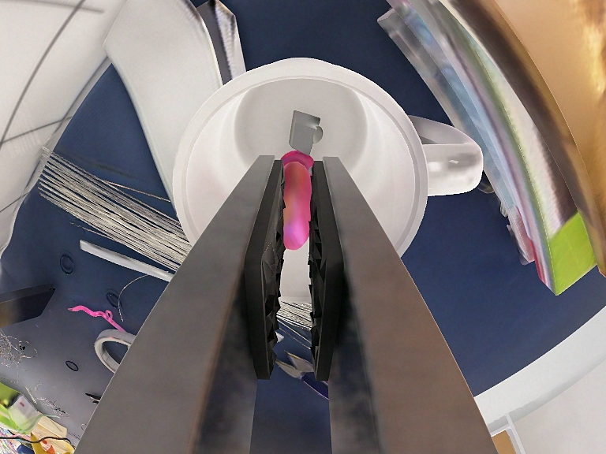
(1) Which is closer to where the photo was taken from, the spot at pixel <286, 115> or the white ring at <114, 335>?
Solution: the spot at pixel <286, 115>
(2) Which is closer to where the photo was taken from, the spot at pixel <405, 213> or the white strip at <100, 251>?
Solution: the spot at pixel <405, 213>
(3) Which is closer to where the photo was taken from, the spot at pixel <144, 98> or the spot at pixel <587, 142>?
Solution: the spot at pixel <587, 142>
